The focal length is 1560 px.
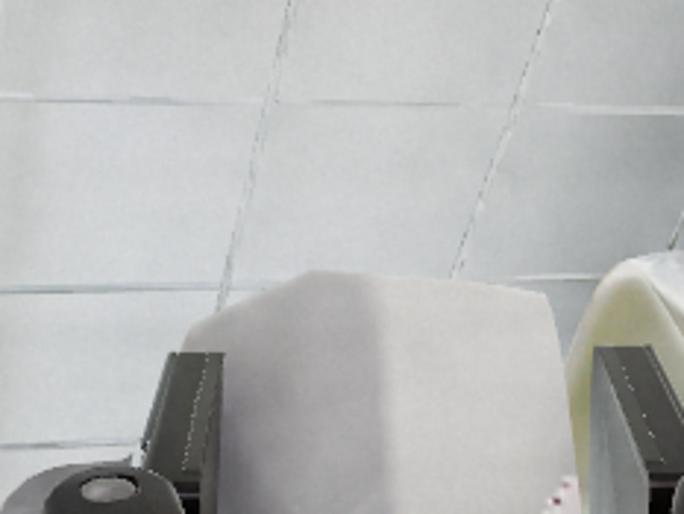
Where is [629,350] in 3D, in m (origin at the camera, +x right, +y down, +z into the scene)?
(0.032, 0.010, 0.175)

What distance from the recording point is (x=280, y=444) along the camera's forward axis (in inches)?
6.57

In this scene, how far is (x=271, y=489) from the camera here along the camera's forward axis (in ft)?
0.540

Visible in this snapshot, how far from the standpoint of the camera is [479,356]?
17.5cm

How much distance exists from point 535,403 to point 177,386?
3.9cm

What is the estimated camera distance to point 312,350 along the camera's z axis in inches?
6.81

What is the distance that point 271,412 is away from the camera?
0.556ft

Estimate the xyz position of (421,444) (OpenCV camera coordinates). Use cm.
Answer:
(0.8, 2.0, 16.7)

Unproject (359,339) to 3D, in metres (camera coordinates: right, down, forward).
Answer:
(0.002, 0.009, 0.175)

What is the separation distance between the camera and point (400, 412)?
0.555ft

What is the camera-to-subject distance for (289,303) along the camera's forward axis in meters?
0.180

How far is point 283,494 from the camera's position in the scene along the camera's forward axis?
0.164 m

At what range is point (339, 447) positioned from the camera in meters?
0.166
